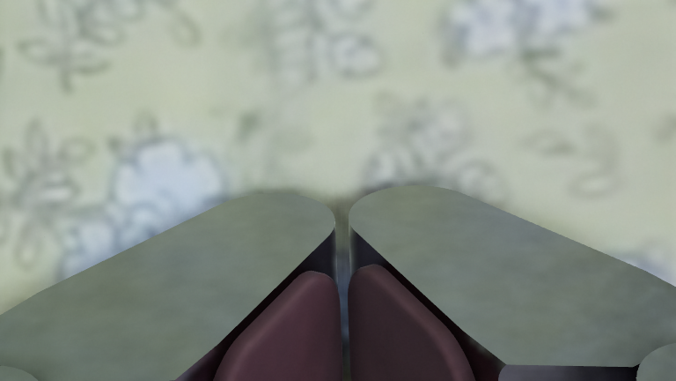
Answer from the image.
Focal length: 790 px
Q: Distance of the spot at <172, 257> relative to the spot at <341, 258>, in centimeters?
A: 4.5 centimeters
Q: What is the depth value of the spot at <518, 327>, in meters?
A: 0.092 meters
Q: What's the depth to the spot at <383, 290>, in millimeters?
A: 104 millimeters
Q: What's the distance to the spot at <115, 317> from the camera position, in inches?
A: 3.8 inches
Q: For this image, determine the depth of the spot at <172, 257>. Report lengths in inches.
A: 4.3 inches
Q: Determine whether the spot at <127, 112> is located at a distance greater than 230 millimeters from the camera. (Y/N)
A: N
